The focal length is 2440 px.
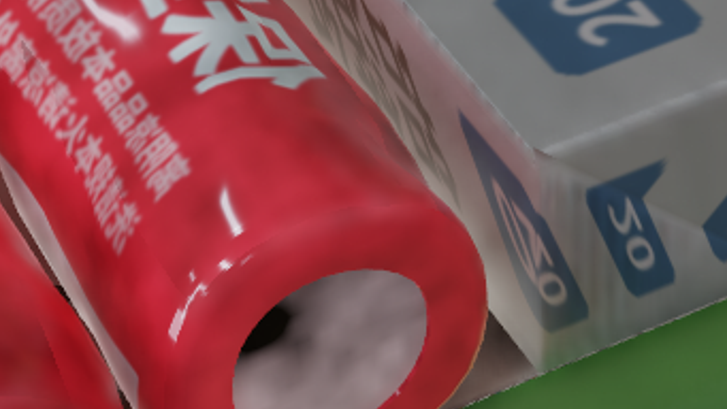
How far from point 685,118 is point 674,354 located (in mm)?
42

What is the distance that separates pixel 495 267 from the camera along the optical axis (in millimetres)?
358

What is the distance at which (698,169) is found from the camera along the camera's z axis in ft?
1.13

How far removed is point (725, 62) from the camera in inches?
13.30

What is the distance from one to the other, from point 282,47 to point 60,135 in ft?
0.11

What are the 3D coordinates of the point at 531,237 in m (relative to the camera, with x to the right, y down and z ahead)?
(0.023, 0.005, 0.340)

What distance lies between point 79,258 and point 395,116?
0.209 ft

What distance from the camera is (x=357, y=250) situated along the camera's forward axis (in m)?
0.32

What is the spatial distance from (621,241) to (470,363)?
0.03m

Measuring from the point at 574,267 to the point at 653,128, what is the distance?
0.079 ft

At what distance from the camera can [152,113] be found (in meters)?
0.33

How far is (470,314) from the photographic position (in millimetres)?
334

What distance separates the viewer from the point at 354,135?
0.33 m

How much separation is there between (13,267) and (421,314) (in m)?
0.06

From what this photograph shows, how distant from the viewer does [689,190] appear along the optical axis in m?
0.35

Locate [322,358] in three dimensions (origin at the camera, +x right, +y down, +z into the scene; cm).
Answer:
(-0.5, 2.1, 32.7)

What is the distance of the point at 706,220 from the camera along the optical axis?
35.3 centimetres

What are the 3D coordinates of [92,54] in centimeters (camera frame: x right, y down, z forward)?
(-3.8, -2.1, 34.6)
